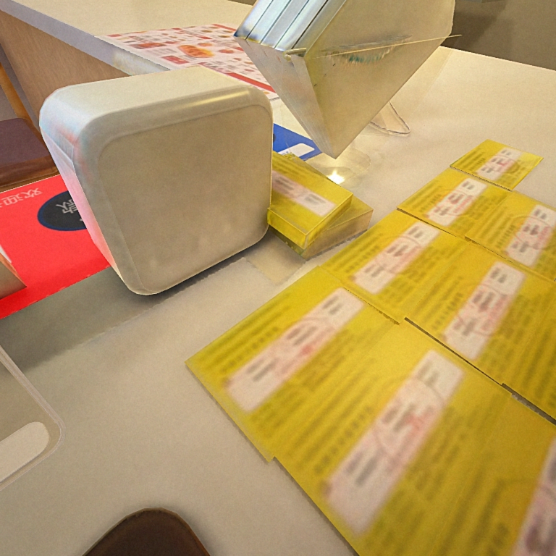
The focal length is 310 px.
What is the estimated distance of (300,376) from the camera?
0.450ft

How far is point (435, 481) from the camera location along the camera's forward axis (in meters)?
0.112

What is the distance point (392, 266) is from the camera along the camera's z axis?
0.611 ft

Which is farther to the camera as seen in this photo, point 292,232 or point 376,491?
point 292,232

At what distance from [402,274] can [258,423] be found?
0.380 ft

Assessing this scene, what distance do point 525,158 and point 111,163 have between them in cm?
35.8

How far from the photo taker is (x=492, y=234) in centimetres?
21.1

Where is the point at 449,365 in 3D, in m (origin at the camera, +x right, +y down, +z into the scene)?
(0.079, 0.040, 0.144)

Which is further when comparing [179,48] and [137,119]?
[179,48]

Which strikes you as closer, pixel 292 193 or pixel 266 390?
pixel 266 390

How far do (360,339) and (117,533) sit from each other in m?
0.116

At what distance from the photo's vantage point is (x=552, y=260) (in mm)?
199

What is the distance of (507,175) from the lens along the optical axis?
0.274 metres

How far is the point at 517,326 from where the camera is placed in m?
0.161

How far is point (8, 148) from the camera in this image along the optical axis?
1.051 metres

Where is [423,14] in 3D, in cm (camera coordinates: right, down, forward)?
(8.7, -15.7, 18.7)

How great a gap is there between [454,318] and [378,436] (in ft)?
0.255
